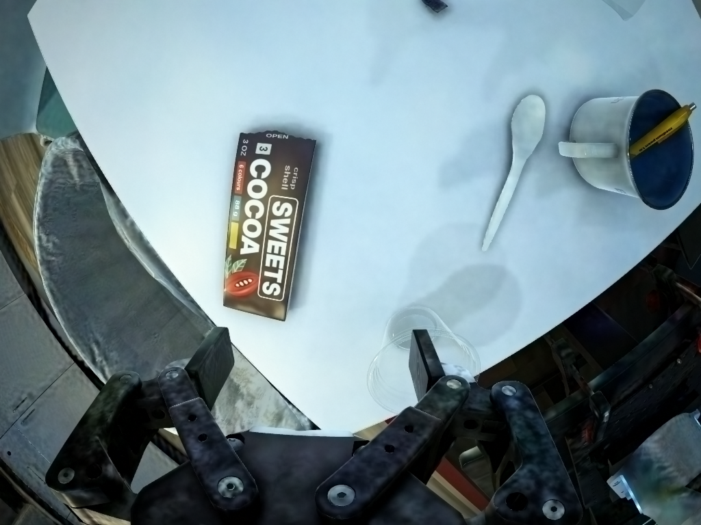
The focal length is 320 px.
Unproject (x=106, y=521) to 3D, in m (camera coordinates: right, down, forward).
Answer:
(-0.067, 0.072, 0.050)

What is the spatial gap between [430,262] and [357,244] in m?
0.070

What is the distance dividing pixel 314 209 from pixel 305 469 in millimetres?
233

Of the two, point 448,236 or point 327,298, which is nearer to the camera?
point 448,236

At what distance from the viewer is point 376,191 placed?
272 mm

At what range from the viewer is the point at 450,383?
100 millimetres

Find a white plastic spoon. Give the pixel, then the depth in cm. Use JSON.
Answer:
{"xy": [530, 118], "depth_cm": 23.8}

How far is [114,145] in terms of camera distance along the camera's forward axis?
0.858 ft

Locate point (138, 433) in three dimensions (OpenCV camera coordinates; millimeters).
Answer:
(-82, 66, 94)

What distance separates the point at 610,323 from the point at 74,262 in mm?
893

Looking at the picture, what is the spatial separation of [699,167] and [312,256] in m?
0.506

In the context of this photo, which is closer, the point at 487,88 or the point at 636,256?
the point at 487,88

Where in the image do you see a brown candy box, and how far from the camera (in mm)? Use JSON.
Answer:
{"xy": [285, 171], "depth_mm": 252}

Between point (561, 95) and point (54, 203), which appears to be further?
point (54, 203)

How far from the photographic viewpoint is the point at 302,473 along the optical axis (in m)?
0.069

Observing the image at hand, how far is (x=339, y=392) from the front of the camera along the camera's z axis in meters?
0.352

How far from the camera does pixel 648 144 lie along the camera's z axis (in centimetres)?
17.9

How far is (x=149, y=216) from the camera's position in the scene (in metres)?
0.288

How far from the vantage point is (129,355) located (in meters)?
0.466
